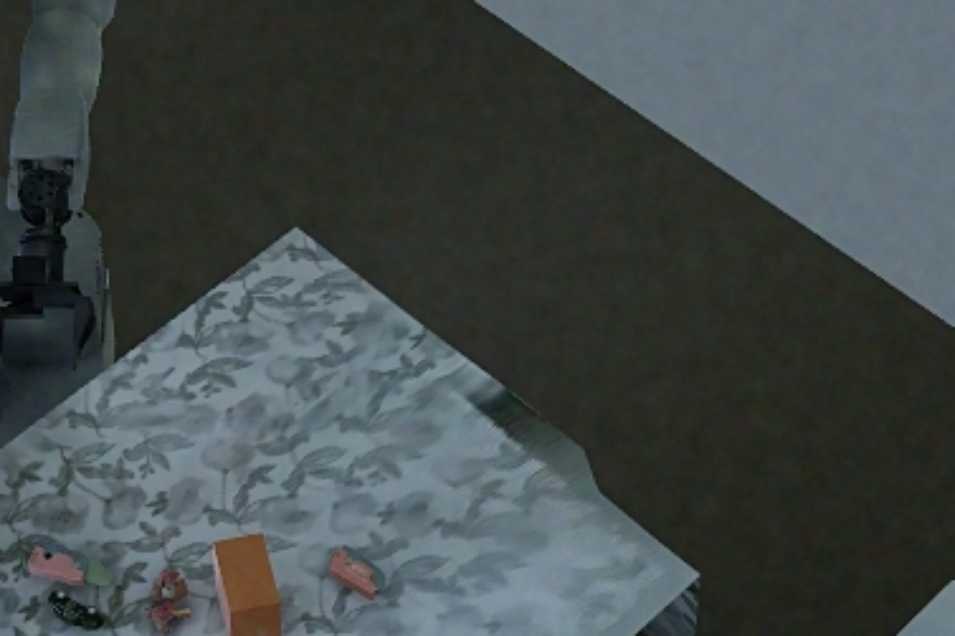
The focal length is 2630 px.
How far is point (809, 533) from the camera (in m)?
4.116
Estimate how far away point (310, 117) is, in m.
4.757
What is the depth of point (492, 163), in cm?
466.2
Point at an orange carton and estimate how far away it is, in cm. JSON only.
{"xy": [259, 606], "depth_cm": 310.8}
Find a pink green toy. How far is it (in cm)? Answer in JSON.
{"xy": [77, 563], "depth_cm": 325.9}
